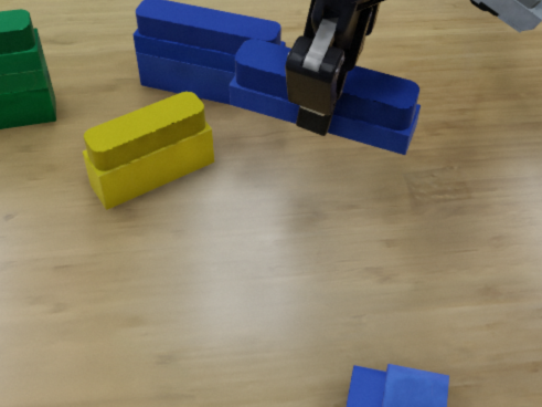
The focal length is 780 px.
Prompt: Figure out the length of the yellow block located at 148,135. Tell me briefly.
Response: 0.098 m, roughly.

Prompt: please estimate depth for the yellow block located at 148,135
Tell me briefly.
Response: Approximately 0.575 m.

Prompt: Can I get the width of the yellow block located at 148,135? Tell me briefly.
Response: About 0.064 m.

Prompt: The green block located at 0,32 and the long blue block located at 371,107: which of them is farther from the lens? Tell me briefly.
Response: My answer is the green block.

